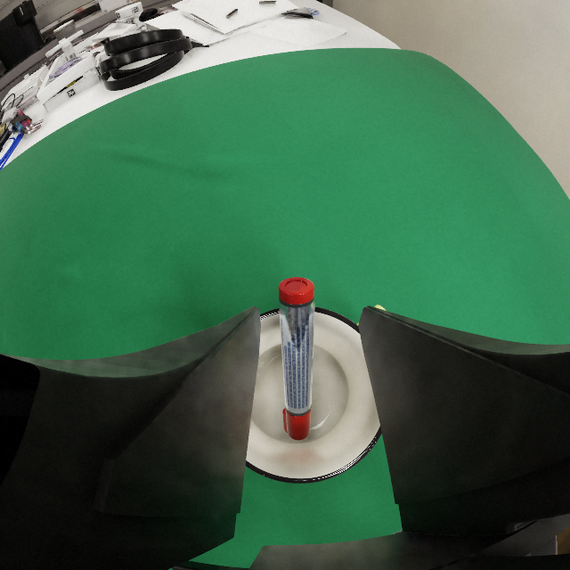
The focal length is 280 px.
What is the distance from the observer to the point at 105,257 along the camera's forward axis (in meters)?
0.262

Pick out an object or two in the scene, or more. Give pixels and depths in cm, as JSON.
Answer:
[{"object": "red marker cap", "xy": [301, 430], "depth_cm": 17.8}]

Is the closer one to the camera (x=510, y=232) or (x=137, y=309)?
(x=137, y=309)

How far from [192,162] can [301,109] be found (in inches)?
6.68

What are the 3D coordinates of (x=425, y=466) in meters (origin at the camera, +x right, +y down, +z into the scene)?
(0.032, 0.042, 0.050)

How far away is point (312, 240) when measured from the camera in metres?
0.266

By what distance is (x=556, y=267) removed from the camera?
0.845ft

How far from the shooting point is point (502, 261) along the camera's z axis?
260 mm

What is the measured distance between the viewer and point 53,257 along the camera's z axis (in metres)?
0.264

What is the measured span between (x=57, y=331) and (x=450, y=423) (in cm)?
33.4

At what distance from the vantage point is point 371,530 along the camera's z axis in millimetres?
169

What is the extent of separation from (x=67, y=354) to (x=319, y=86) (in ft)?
1.620

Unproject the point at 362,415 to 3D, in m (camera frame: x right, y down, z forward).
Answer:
(0.046, 0.077, 0.150)

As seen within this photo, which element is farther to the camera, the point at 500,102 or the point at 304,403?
the point at 500,102

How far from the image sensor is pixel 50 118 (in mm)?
422

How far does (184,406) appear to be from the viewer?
0.030 meters

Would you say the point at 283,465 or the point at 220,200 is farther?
the point at 220,200

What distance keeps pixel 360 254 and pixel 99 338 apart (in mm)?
266
